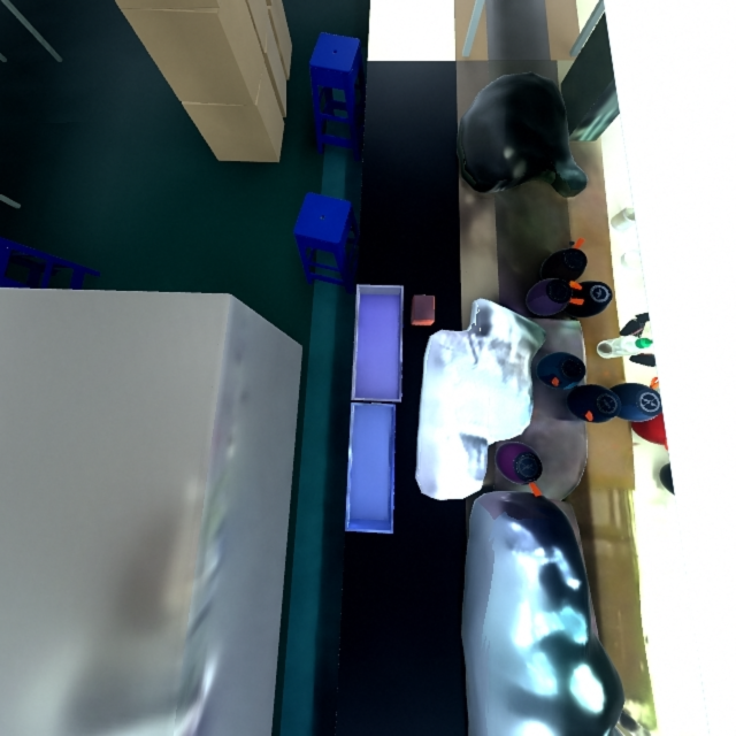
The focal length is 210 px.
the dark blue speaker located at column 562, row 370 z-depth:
717 millimetres
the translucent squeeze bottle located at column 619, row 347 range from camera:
728 millimetres
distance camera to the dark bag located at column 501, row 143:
863 millimetres
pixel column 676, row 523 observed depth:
745 millimetres
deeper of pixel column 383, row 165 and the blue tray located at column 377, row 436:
pixel column 383, row 165
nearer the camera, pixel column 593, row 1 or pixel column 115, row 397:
pixel column 115, row 397
